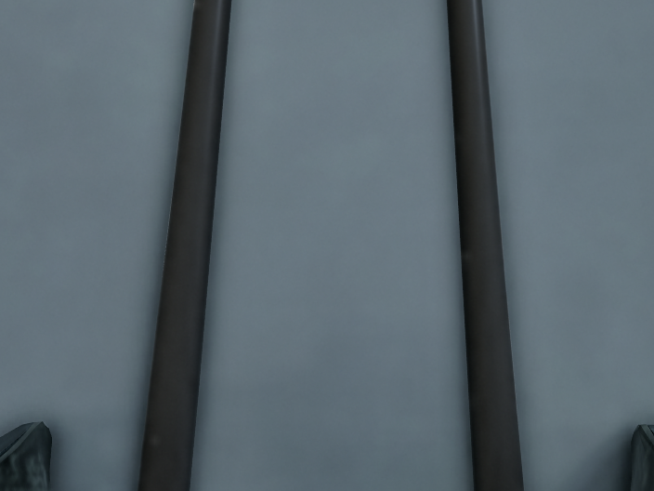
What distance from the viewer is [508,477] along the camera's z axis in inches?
3.73

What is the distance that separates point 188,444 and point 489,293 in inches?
1.86

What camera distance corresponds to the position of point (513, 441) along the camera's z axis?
0.315ft

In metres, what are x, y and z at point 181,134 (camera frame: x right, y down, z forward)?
(-0.022, -0.017, 0.108)

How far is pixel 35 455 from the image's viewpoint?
0.095 m

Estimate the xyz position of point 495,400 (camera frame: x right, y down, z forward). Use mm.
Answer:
(23, 21, 97)

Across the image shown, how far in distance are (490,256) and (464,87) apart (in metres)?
0.026

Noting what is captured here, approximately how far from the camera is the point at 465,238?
0.338 feet

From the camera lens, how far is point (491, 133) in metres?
0.107

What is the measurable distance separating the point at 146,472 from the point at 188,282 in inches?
1.05

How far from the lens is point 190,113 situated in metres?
0.108

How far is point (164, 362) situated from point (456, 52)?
0.064 metres

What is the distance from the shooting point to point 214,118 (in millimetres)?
108

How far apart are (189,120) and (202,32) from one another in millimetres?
15

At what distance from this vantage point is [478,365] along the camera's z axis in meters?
0.098

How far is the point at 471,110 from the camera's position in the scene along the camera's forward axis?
0.348ft

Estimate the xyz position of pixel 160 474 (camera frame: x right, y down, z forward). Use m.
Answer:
(-0.023, 0.031, 0.097)
